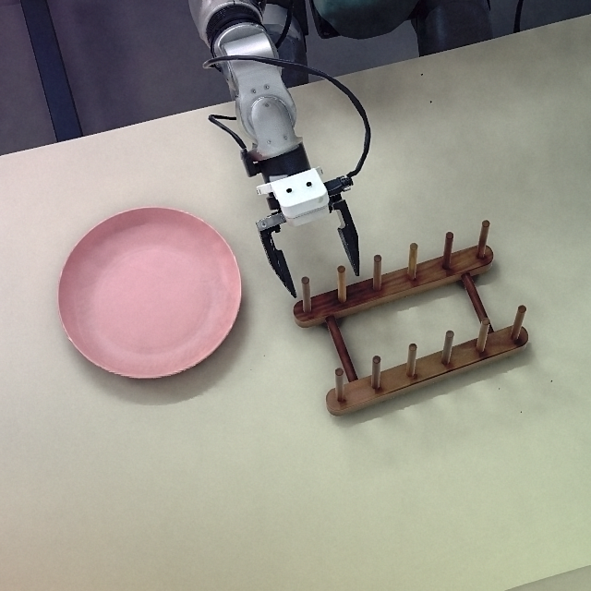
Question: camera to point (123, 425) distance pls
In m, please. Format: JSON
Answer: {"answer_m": 1.55}

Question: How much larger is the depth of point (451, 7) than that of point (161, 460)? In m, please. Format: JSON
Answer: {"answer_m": 0.30}

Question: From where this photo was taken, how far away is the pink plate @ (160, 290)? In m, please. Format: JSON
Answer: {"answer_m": 1.60}

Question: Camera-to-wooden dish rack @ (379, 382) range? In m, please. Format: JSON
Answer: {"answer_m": 1.54}

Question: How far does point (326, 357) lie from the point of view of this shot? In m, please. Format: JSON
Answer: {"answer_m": 1.57}

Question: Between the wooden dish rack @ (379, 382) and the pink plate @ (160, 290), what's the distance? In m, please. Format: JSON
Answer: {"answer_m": 0.25}

